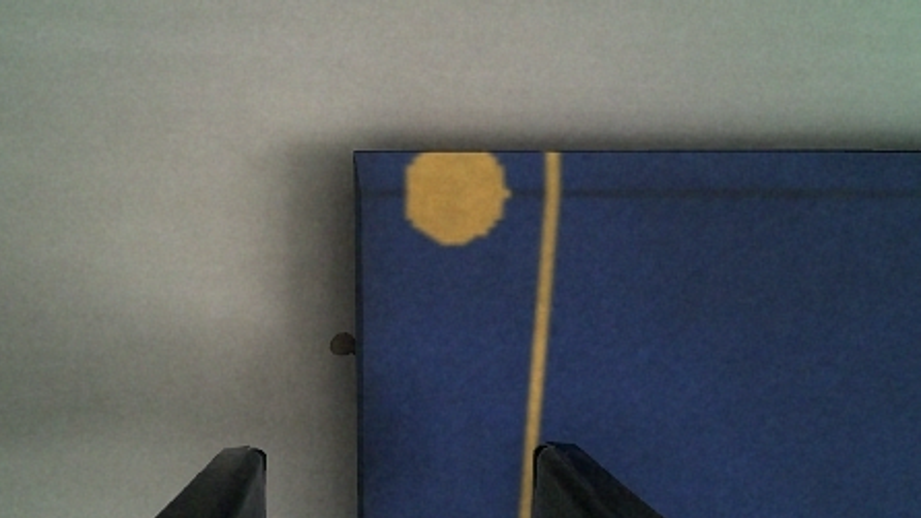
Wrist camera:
How far across, left or right, is the point at <827, 469> from the jaws in millimetres? Tell me briefly. For the point at <827, 469>: 77 mm right.
Looking at this frame, should the TCP go left to align with the point at <719, 331>? Answer yes or no. no
Lateral shift needed to align the end effector with the point at <440, 450> in millimetres? Tell me briefly. 8 mm right, roughly.
Estimate the distance between the camera and the point at <440, 450>. (Unit: millimetres) Tell me briefly. Roughly 135 mm from the viewpoint.
What's the distance from my viewpoint to the point at <827, 469> in millimetres? Tell me briefly. Somewhere near 139 mm.
How far forward along the gripper's axis does the point at <719, 331> sit relative to the gripper's fingertips in millimetres? Tell me briefly. I'd say 16 mm.
